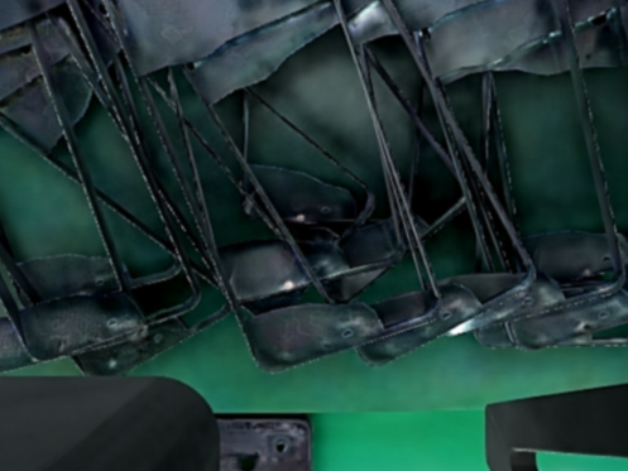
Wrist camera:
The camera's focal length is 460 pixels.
How far apart, point to point, are point column 402, row 288 and point column 350, row 365?
[1] 2.4 cm [2] 8.9 cm [3] 4.6 cm [4] 17.2 cm
3
How far from the camera would you say point column 526, row 148 is?
[1] 43.0 cm [2] 20.9 cm [3] 30.0 cm
2
Of point column 415, row 470 and point column 435, row 225, which sits deeper in the scene?
[1] point column 415, row 470 [2] point column 435, row 225
1
